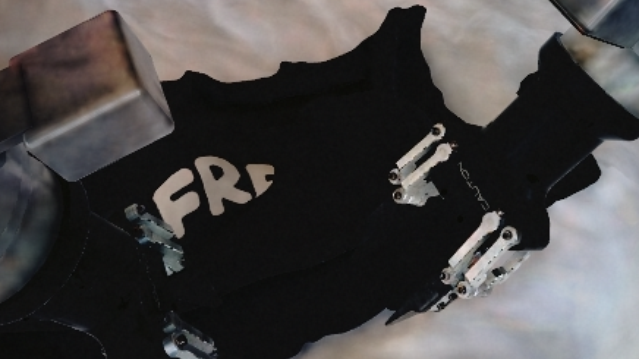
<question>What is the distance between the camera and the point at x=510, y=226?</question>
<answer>Roughly 34.2 centimeters</answer>
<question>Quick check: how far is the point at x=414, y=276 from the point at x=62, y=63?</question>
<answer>Roughly 32.7 centimeters</answer>
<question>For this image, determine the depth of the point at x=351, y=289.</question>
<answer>Roughly 47.3 centimeters</answer>
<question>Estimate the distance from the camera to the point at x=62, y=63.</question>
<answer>Roughly 20.4 centimeters</answer>
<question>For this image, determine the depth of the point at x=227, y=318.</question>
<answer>Roughly 46.2 centimeters</answer>
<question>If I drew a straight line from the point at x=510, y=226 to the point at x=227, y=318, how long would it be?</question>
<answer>Roughly 21.9 centimeters</answer>
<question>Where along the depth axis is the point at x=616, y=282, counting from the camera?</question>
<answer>Roughly 49.4 centimeters</answer>
